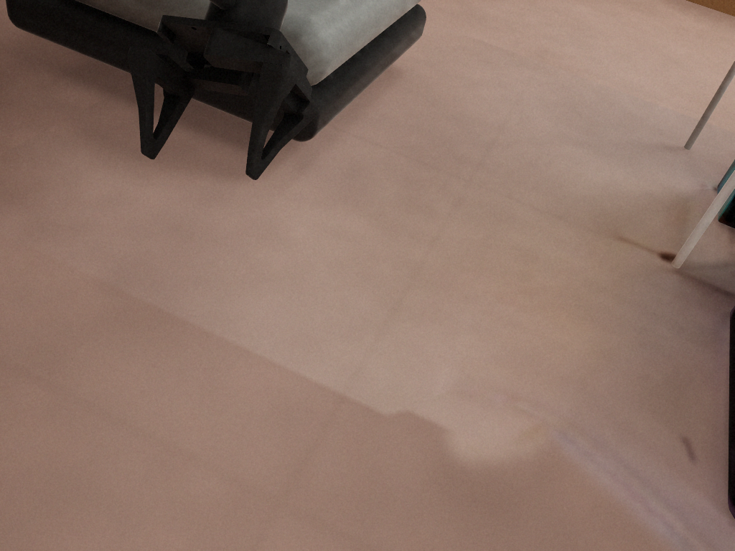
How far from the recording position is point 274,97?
18.68 inches

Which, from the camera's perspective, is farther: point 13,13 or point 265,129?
point 13,13

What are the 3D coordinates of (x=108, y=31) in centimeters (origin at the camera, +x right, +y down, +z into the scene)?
(-34.5, -32.5, 90.5)

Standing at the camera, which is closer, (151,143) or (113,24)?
(151,143)

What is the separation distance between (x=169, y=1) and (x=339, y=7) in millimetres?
214

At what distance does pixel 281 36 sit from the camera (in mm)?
485

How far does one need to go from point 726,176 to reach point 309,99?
890 millimetres

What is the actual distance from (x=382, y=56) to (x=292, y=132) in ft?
1.910

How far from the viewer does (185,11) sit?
849 mm

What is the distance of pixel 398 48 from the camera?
1105 mm

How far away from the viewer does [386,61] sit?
1.071m

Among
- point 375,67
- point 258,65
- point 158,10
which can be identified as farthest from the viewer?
point 375,67

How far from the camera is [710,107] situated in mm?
1202

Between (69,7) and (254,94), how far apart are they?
291 mm

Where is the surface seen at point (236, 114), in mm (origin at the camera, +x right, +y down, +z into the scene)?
(-174, -214, 902)

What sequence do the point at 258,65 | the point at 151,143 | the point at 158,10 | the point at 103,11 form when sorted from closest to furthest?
the point at 258,65 < the point at 151,143 < the point at 158,10 < the point at 103,11

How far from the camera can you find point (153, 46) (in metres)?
0.894

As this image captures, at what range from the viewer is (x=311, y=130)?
2.891ft

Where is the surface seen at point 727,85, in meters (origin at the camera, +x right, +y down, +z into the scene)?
(0.623, -0.329, 1.174)

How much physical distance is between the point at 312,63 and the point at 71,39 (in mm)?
359

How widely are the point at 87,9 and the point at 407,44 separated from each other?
0.505 metres

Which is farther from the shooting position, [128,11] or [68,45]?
[68,45]

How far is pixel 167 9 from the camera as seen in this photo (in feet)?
2.808
